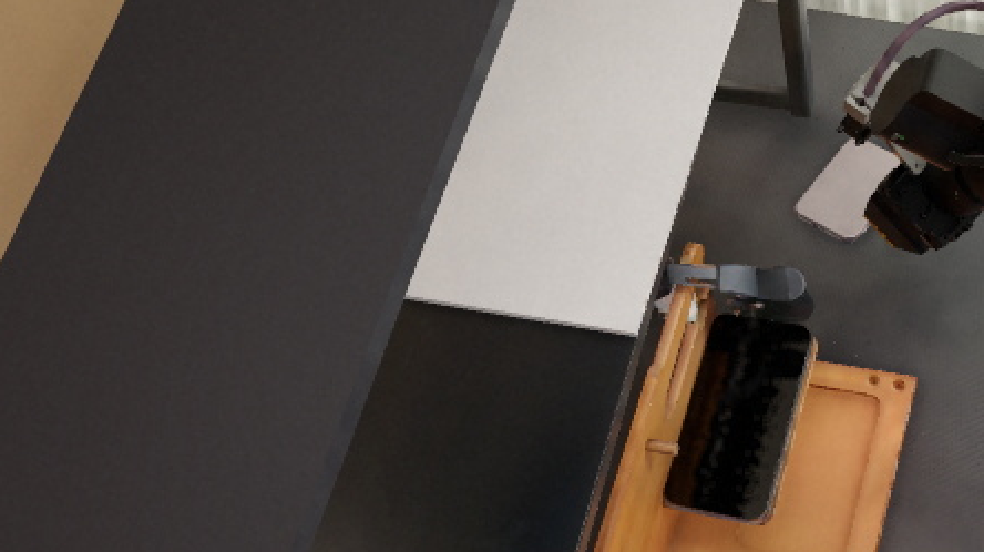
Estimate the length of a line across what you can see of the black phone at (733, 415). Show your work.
Real size: about 8.0 cm
Endpoints: (687, 403), (791, 430)
Apparent size = sqrt((791 - 687)^2 + (430 - 403)^2) = 107 px
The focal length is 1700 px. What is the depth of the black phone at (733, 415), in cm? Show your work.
Depth = focal length * real size / apparent size = 1700 * 8.0 / 107 = 127.1 cm
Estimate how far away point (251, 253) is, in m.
0.820
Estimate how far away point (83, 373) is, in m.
0.812
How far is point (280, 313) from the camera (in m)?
0.801
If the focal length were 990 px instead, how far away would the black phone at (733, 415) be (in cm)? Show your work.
Depth = focal length * real size / apparent size = 990 * 8.0 / 107 = 74.0 cm
